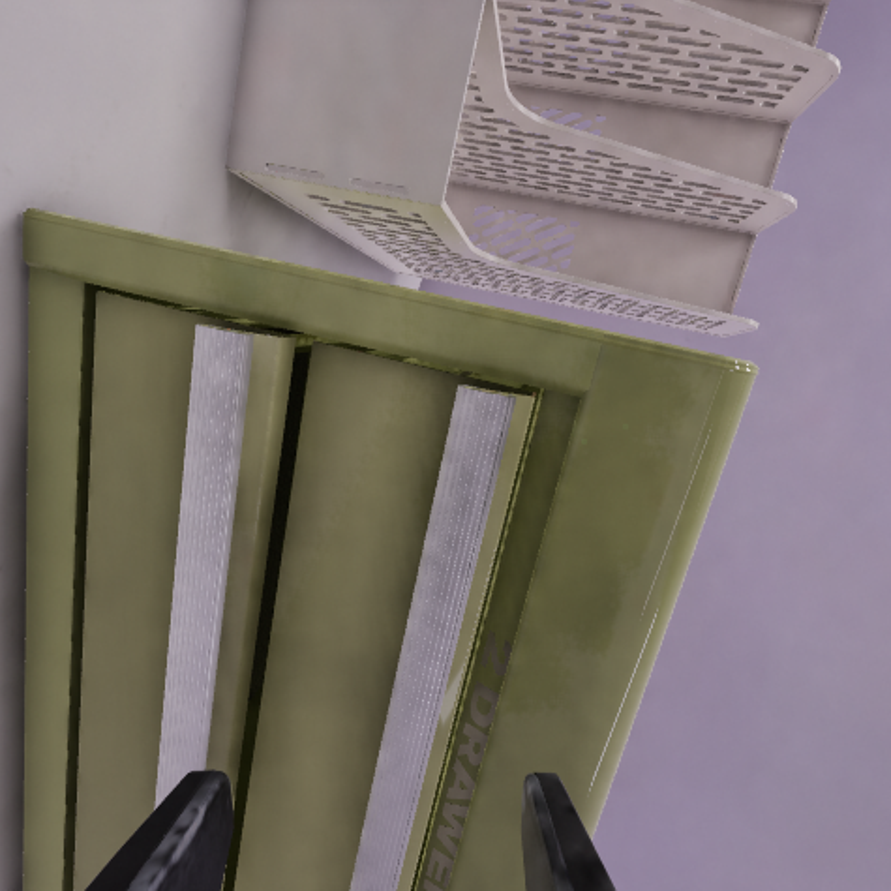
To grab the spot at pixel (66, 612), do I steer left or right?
Left.
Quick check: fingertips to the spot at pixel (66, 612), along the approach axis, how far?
About 8.6 cm.
